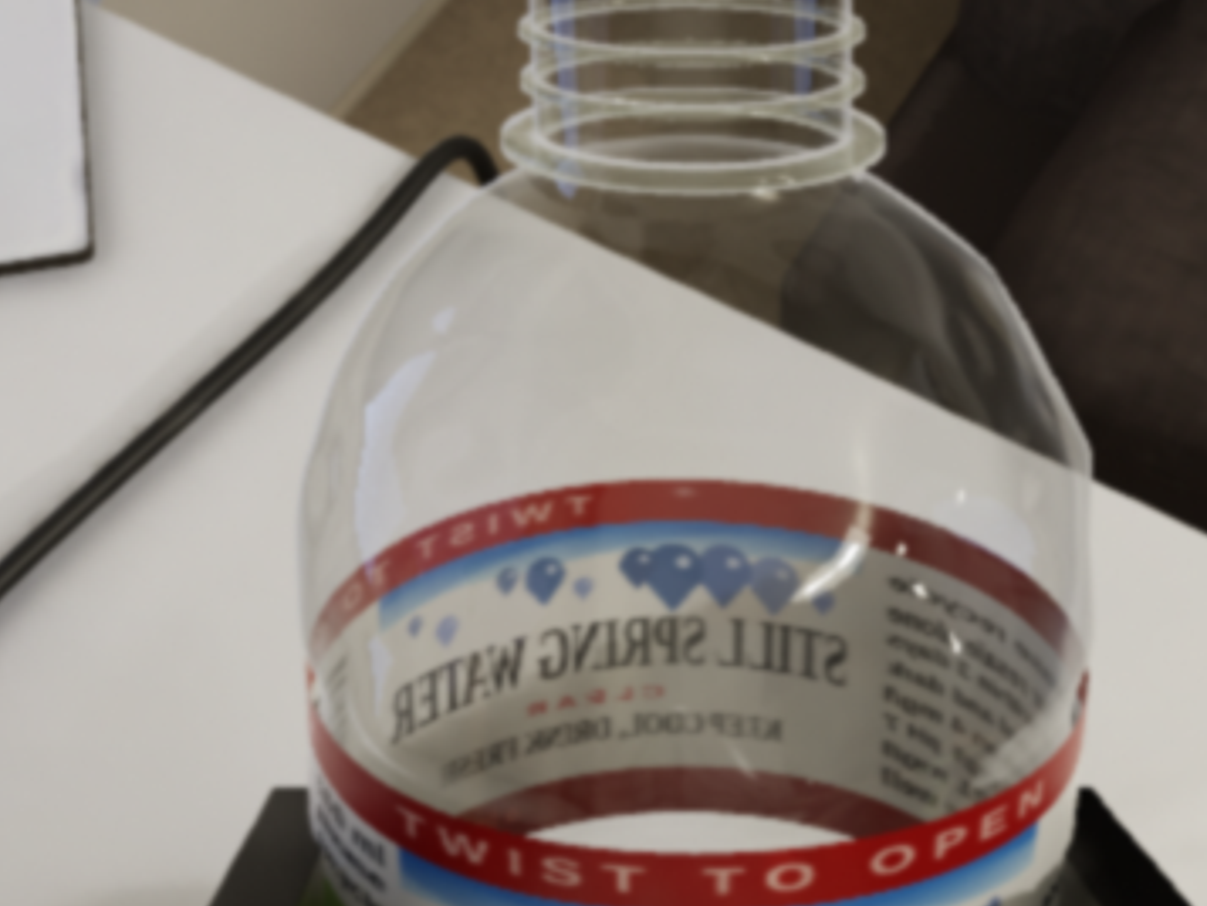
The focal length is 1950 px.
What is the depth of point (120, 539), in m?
0.438
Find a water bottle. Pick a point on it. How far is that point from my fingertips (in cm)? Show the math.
Where the fingertips would meet: pixel (684, 892), depth ≈ 17.7 cm
Water bottle: pixel (833, 789), depth ≈ 13.1 cm
Ahead = object depth − fingertip depth = 13.1 − 17.7 = -4.6 cm
Right of the fingertips ≈ 0.9 cm
Down from the fingertips ≈ -2.3 cm
Distance = √(ahead² + right² + down²) = √((-4.6)² + 0.9² + (-2.3)²) = 5.2 cm
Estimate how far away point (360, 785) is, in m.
0.145
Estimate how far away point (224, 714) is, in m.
0.412
